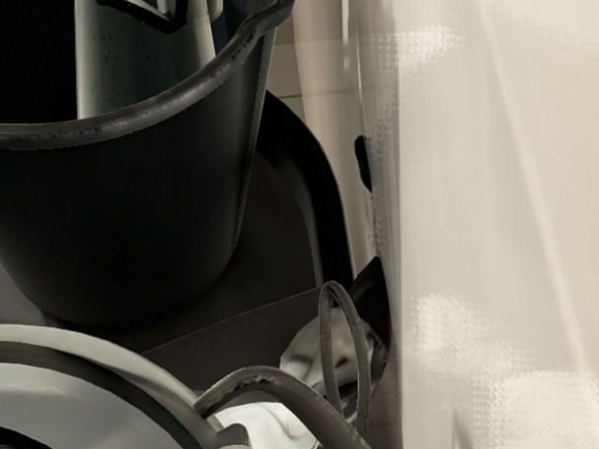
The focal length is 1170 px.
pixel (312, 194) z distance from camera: 0.859m
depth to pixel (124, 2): 0.653m
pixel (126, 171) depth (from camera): 0.674m
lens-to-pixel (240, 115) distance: 0.735m
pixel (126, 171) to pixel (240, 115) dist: 0.095m
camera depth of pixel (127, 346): 0.841m
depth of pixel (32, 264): 0.774m
